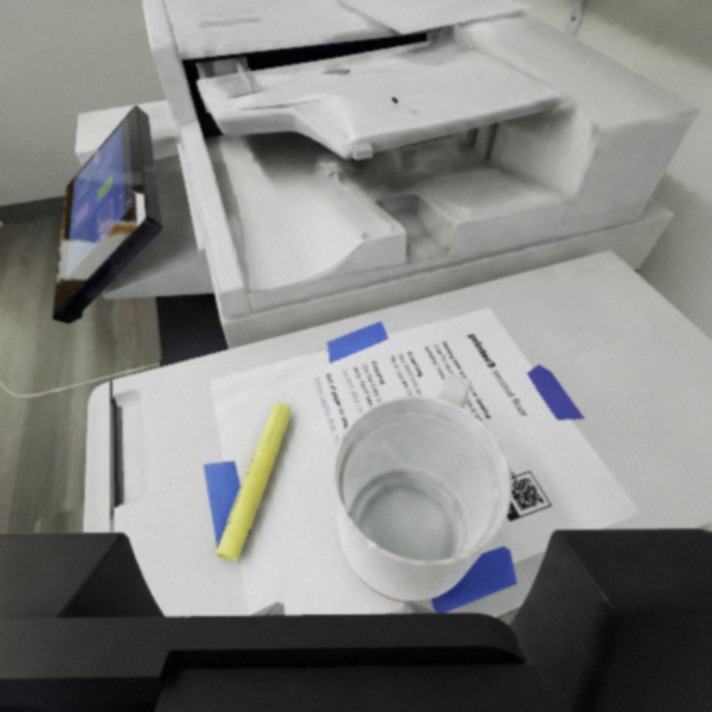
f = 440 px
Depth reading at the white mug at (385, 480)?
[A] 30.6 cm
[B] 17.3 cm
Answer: A
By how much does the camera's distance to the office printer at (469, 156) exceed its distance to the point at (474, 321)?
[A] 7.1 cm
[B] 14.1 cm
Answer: B
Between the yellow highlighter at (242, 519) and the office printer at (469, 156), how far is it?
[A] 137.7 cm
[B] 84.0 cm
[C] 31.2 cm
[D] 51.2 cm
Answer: D
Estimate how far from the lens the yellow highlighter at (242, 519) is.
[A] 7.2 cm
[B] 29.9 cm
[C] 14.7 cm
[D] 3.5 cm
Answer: B
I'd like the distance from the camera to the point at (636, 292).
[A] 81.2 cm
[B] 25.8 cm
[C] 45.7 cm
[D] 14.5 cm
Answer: C
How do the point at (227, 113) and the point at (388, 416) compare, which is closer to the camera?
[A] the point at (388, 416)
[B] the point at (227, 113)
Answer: A
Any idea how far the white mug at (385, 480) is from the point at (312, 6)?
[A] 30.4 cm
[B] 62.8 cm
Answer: B
